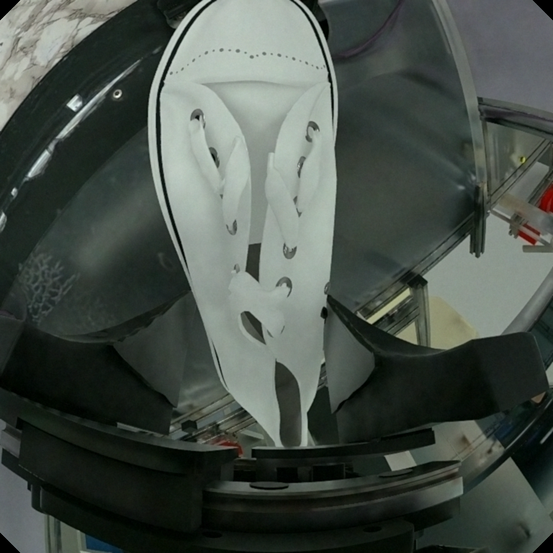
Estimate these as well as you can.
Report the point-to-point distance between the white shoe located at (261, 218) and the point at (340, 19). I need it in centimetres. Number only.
28.0
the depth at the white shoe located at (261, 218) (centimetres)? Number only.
12.5
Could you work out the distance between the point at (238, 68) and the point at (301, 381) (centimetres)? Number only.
14.5
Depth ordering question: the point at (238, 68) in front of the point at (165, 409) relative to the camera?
yes
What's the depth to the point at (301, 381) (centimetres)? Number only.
12.8
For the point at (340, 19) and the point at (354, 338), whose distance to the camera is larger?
point at (340, 19)
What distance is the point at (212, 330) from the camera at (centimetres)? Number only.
13.0
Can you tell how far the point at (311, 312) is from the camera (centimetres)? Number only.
11.8
